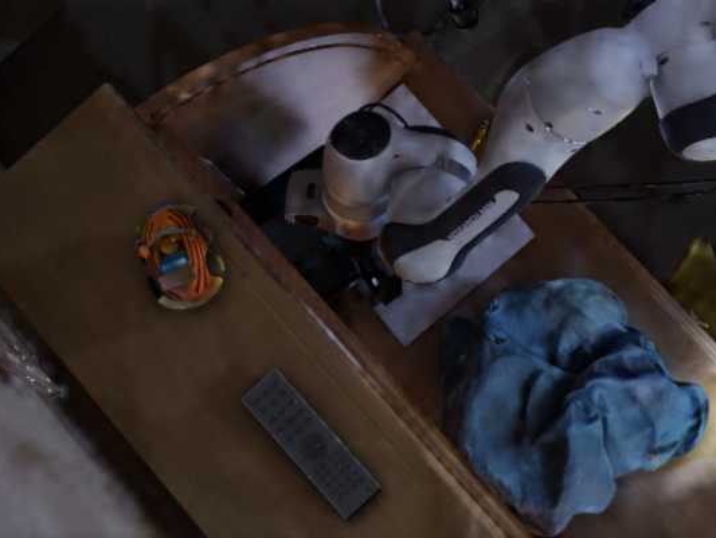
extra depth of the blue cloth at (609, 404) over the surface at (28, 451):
0.51 meters
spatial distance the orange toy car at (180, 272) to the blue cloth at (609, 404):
0.56 meters
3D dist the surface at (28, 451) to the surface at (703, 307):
1.20 meters
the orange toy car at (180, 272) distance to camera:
2.98 meters
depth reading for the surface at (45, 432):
2.86 meters
